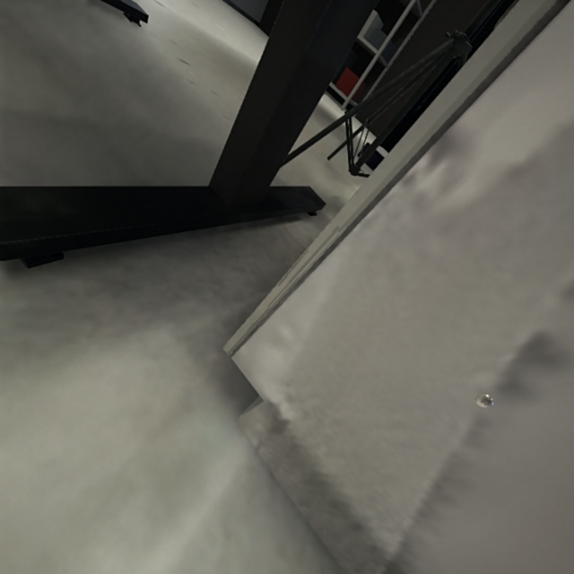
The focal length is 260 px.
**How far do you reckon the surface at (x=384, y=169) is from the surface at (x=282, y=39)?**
It's about 28.7 centimetres.

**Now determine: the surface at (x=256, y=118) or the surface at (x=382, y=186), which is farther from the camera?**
The surface at (x=256, y=118), by depth.

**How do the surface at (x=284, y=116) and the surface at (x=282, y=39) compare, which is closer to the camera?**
The surface at (x=282, y=39) is closer.

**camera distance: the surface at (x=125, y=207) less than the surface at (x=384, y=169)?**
No

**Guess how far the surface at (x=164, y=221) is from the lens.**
Approximately 32.0 centimetres.

